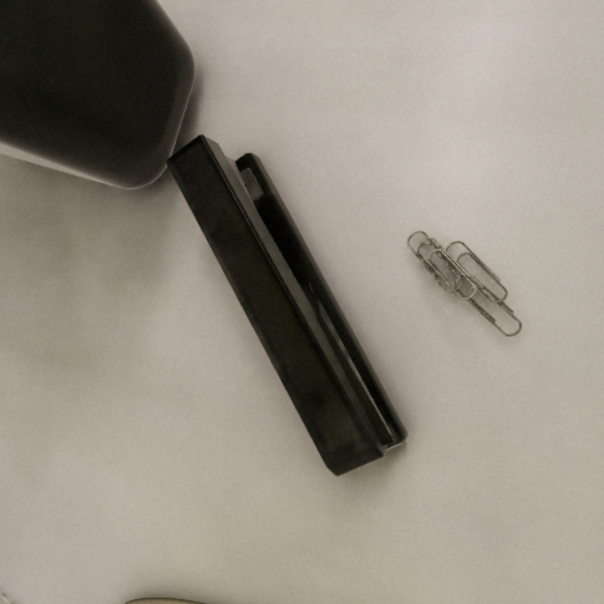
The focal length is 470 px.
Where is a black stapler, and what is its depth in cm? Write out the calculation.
Position in the image: (308, 350)
Opposite edges: (200, 134), (373, 461)
Size in the image = √((373 - 200)² + (461 - 134)²) = 370 px
True size ≈ 16.0 cm
Depth = focal length × true size / size in the image = 470 × 16.0 / 370 = 20.3 cm
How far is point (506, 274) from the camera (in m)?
0.212
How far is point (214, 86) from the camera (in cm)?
28.7
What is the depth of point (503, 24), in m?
0.226
